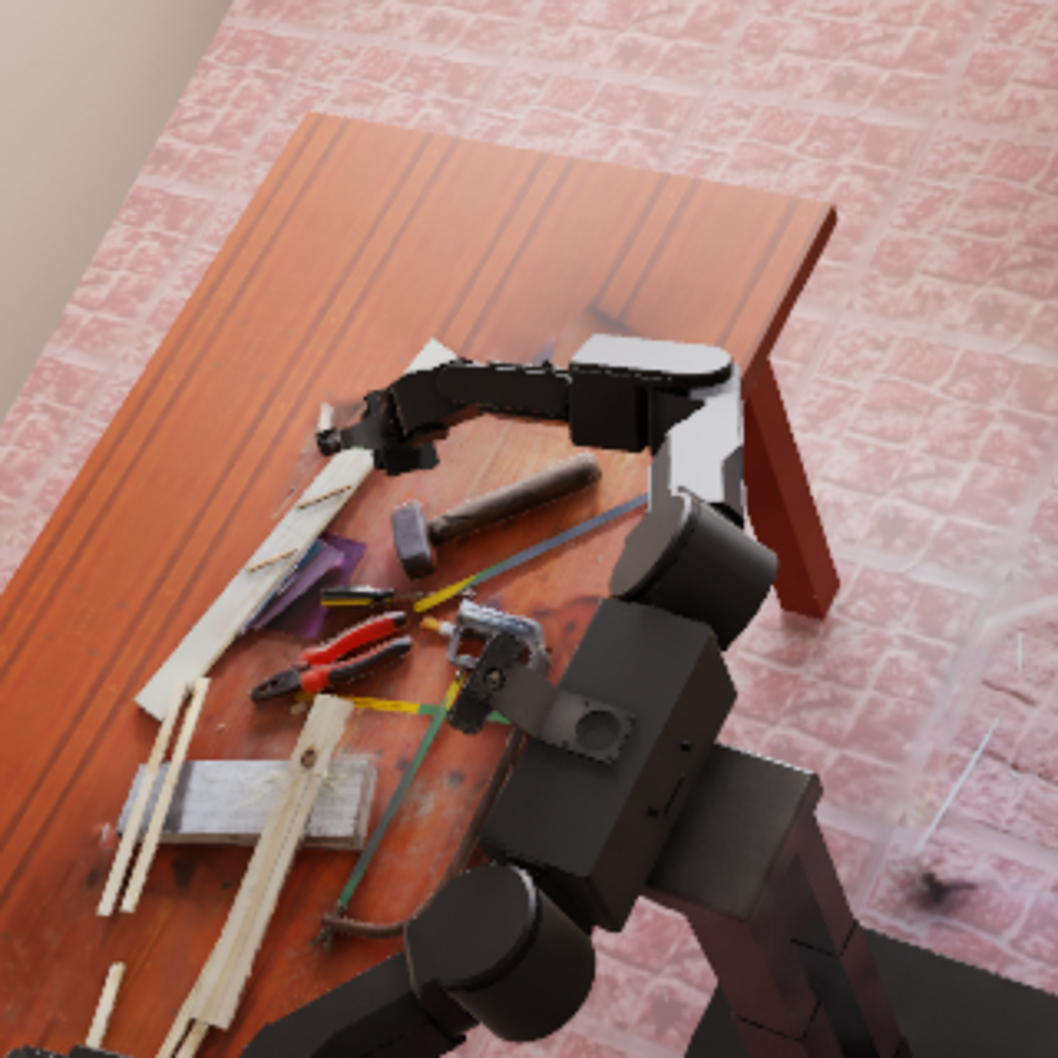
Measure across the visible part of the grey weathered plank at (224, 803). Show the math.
Physical size: about 10.1 cm
Edge pixels: (224, 760), (224, 845)
Size in the image = 845 - 760 = 85 px
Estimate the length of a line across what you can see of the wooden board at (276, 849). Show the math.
Physical size: about 39.8 cm
Edge pixels: (207, 1024), (337, 697)
Size in the image = sqrt((337 - 207)^2 + (1024 - 697)^2) = 352 px
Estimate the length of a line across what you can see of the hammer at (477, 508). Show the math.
Physical size: about 25.6 cm
Edge pixels: (397, 549), (589, 453)
Size in the image = sqrt((589 - 397)^2 + (549 - 453)^2) = 215 px
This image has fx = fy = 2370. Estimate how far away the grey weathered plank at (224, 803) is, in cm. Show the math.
Depth = focal length * physical size / size in the image = 2370 * 10.1 / 85 = 281.6 cm
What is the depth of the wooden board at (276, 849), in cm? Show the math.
Depth = focal length * physical size / size in the image = 2370 * 39.8 / 352 = 268.0 cm
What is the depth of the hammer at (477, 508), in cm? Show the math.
Depth = focal length * physical size / size in the image = 2370 * 25.6 / 215 = 282.2 cm
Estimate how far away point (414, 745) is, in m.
2.714
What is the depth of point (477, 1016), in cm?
202.9
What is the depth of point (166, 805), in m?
2.748
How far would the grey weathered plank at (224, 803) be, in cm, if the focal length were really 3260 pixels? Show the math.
Depth = focal length * physical size / size in the image = 3260 * 10.1 / 85 = 387.4 cm
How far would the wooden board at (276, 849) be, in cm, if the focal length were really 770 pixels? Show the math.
Depth = focal length * physical size / size in the image = 770 * 39.8 / 352 = 87.1 cm
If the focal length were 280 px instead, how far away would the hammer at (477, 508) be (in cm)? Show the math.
Depth = focal length * physical size / size in the image = 280 * 25.6 / 215 = 33.3 cm
